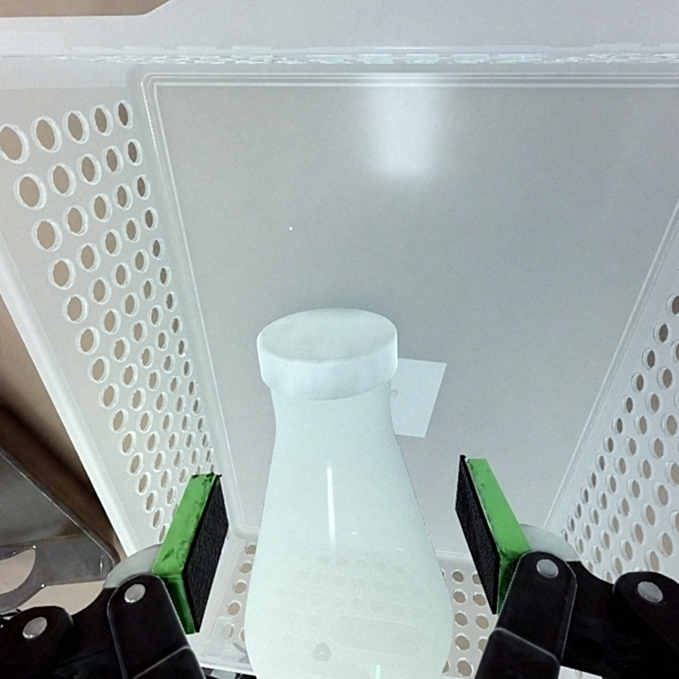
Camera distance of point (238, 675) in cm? 75.0 cm
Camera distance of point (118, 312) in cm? 15.7 cm
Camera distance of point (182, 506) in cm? 12.6 cm
